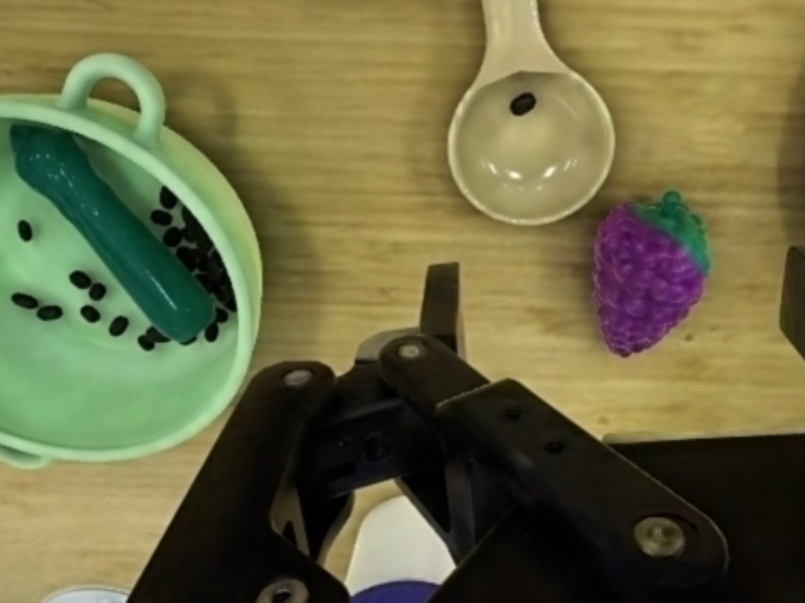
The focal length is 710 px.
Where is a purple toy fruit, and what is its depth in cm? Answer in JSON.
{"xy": [674, 259], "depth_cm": 27.8}
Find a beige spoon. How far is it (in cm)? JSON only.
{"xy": [552, 145], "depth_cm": 29.9}
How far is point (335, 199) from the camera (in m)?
0.312
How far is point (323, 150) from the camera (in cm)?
30.2
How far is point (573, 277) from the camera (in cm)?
33.0
